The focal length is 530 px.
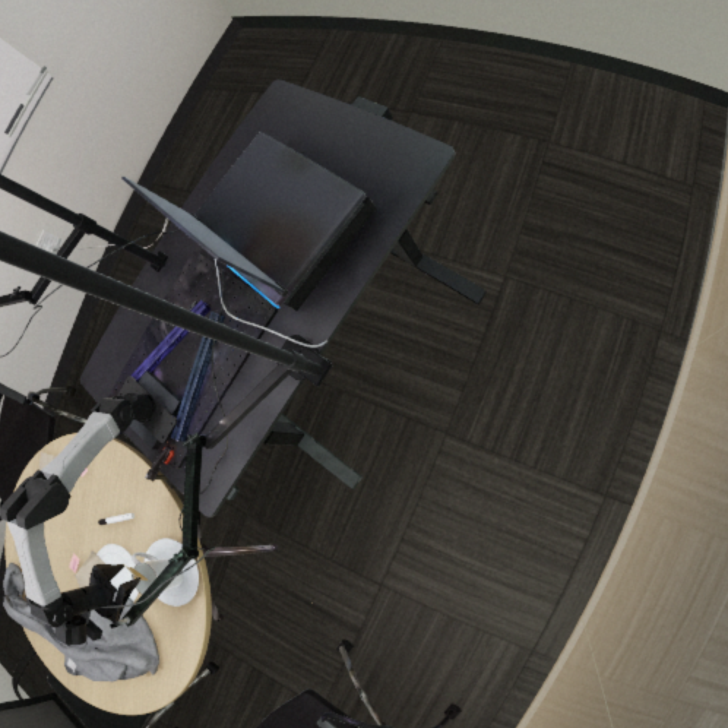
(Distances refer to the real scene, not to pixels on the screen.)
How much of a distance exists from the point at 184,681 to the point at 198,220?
122.1 cm

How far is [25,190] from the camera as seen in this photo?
2.836ft

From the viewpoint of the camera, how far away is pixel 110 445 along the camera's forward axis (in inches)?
55.79

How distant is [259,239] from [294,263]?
0.357ft

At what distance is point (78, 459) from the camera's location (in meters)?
0.964

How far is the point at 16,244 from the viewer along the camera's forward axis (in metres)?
0.407

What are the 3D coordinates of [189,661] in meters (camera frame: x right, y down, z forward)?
(-0.470, 0.814, 1.230)

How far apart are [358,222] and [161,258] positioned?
550mm

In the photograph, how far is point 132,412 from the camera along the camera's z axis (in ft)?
3.607

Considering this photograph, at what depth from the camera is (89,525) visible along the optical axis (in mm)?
1399

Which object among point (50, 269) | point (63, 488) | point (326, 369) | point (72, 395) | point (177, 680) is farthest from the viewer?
point (72, 395)

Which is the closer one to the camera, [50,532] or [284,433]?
[50,532]

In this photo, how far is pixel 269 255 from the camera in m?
1.065

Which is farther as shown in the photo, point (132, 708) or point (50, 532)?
point (50, 532)

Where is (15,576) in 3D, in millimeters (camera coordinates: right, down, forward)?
(-1187, 738, 1434)

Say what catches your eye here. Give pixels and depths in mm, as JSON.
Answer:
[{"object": "black electronics", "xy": [306, 206], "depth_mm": 1057}]

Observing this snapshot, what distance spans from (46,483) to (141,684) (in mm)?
811

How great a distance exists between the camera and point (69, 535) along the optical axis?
1.420m
